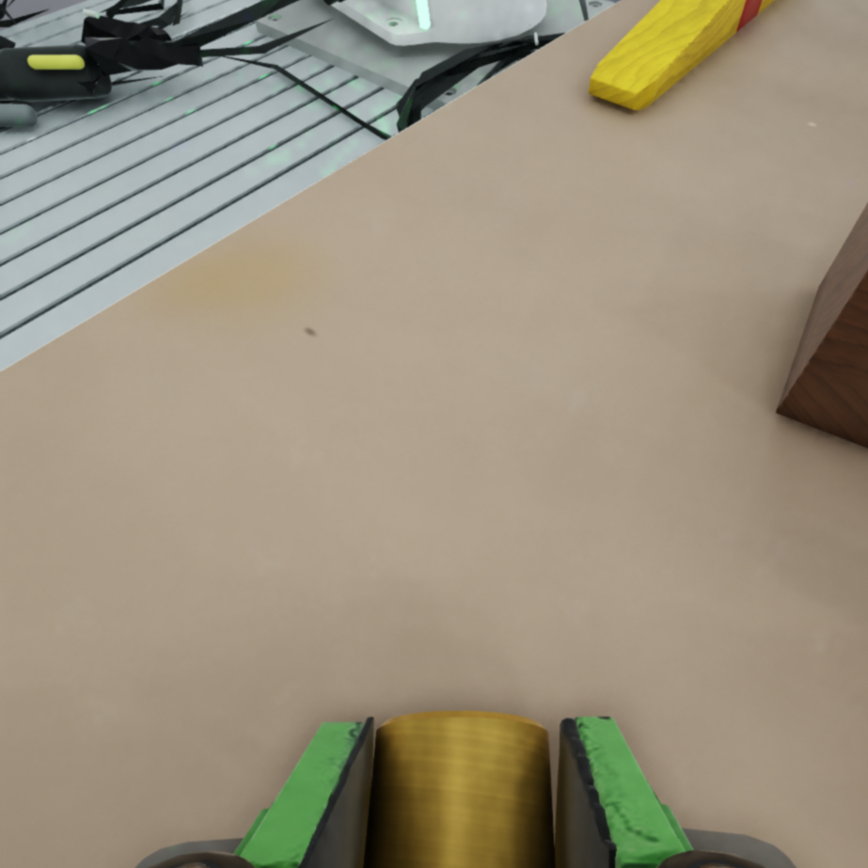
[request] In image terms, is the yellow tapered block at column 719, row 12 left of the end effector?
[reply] no
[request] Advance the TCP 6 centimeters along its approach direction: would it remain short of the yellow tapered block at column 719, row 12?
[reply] yes
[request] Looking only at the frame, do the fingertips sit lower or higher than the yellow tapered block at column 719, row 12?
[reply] lower
